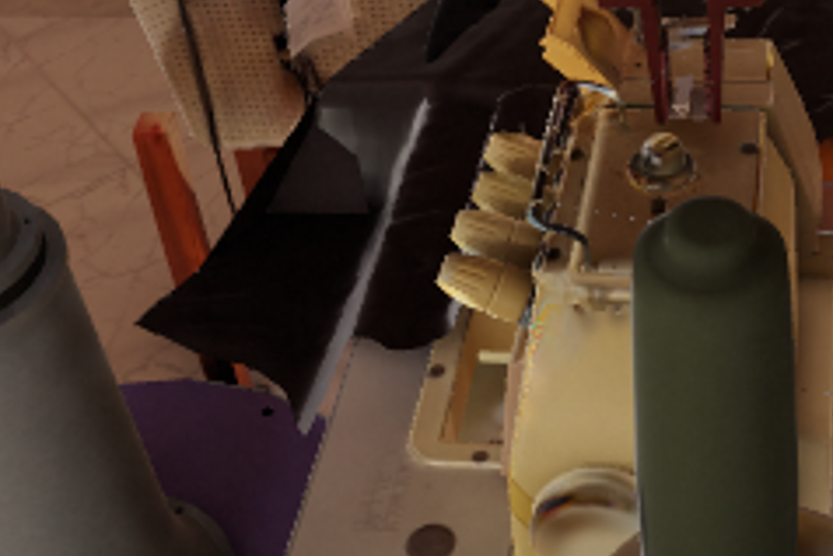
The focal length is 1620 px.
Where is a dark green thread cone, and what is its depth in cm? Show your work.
Pixel: (691, 271)
Endpoints: (633, 420), (797, 415)
Span in pixels = √((797 - 633)² + (420 - 415)²) = 164 px
True span ≈ 5.1 cm
Depth = focal length × true span / span in pixels = 1620 × 5.1 / 164 = 50.4 cm
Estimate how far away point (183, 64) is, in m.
1.553
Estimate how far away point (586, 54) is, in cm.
83.1
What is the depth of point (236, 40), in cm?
152.8
